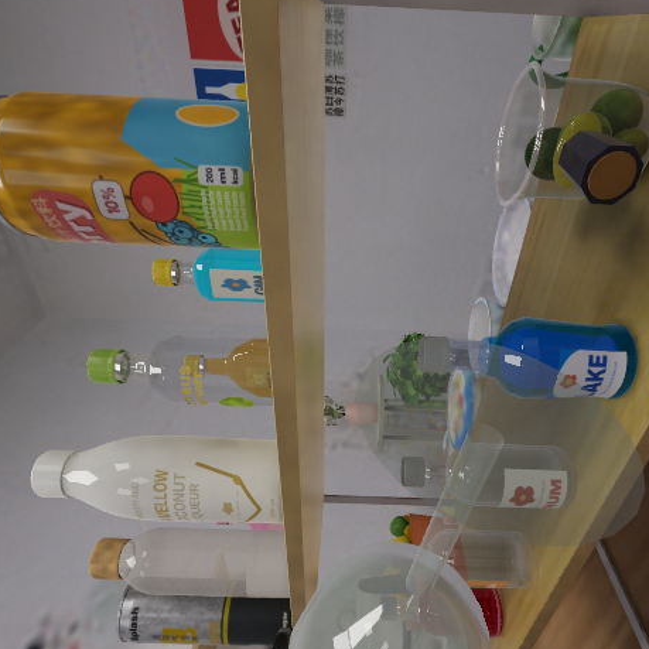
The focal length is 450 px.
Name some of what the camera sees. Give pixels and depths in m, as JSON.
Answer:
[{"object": "clear bottle", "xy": [236, 557], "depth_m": 0.327}, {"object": "white bottle", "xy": [229, 471], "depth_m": 0.273}, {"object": "printed can", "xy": [197, 200], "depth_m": 0.175}]

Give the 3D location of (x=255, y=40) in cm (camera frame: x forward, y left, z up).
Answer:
(13.6, 1.9, 7.8)

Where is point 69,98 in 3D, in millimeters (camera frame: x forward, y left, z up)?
(182, 93, 82)

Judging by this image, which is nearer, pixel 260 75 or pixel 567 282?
pixel 260 75

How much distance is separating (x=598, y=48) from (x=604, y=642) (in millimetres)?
590

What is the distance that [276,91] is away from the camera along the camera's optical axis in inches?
5.58

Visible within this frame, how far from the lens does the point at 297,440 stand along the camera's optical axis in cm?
21.7

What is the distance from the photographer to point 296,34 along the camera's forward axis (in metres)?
0.171

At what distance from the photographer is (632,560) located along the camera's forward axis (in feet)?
1.443

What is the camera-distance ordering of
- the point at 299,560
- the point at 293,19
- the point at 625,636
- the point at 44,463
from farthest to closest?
the point at 625,636, the point at 44,463, the point at 299,560, the point at 293,19

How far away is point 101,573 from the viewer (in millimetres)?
338

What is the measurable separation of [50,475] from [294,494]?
0.163 m

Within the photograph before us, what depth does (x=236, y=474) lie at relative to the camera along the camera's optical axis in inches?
10.73

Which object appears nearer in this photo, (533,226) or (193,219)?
(193,219)

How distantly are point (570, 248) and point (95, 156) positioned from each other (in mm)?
266

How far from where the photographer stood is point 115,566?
33.7 cm

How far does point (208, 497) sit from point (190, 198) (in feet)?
0.586

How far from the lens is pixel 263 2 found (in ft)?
0.431
